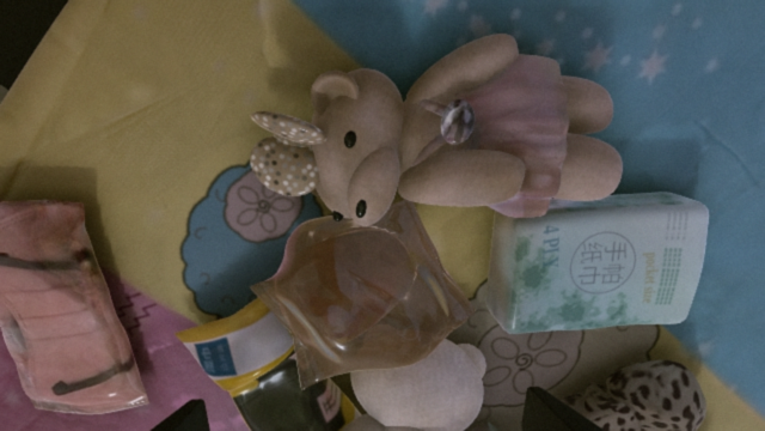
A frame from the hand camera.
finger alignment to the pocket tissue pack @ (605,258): Right: 9 cm / up: 1 cm.
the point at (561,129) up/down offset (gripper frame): Up: 6 cm.
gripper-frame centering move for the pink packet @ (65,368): Left: 13 cm / down: 4 cm.
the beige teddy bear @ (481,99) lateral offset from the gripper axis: Right: 4 cm.
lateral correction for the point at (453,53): Right.
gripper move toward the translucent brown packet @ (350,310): Left: 0 cm / up: 1 cm / forward: 3 cm.
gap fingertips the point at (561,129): 10 cm.
